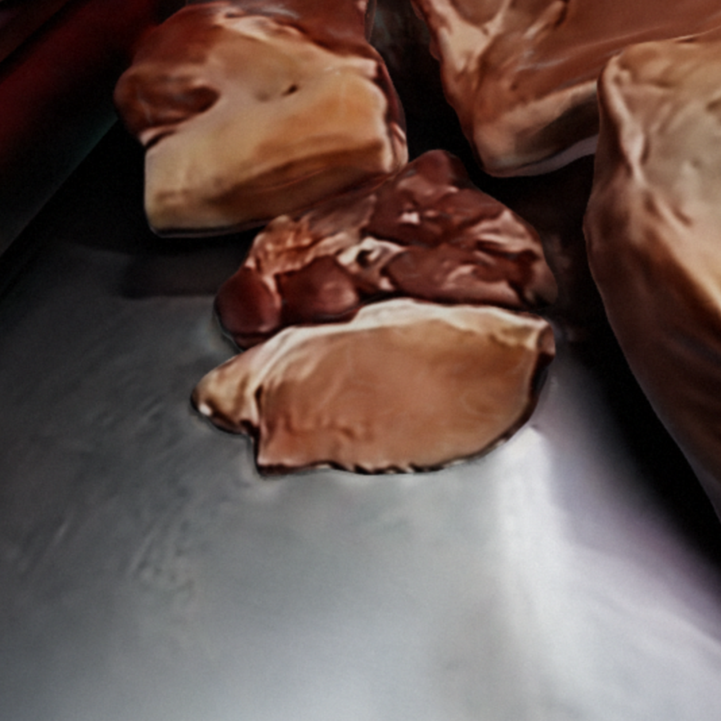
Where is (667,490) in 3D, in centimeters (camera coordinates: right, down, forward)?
(10.7, 4.5, 27.3)

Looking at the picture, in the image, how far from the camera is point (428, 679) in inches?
9.03

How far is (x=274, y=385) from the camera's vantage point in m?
0.277

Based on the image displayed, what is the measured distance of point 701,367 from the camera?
0.216m

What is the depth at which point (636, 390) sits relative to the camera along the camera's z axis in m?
0.301

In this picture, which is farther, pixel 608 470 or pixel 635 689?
pixel 608 470

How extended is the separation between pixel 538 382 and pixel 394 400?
0.053 metres

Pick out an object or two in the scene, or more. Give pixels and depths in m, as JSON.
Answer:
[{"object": "pork chunk", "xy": [289, 123], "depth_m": 0.312}]

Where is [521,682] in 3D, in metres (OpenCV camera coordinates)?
(0.048, 0.095, 0.229)

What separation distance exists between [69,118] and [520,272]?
0.199 meters

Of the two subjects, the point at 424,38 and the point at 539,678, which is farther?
the point at 424,38

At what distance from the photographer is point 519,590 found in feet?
0.814

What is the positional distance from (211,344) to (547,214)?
170 mm

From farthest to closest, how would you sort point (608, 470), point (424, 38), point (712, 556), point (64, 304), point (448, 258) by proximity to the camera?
point (424, 38), point (64, 304), point (448, 258), point (608, 470), point (712, 556)

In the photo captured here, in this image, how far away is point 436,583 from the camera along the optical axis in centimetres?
24.9

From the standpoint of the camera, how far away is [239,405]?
0.281m

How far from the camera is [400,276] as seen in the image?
0.308 m

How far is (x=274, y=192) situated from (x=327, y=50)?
6.8cm
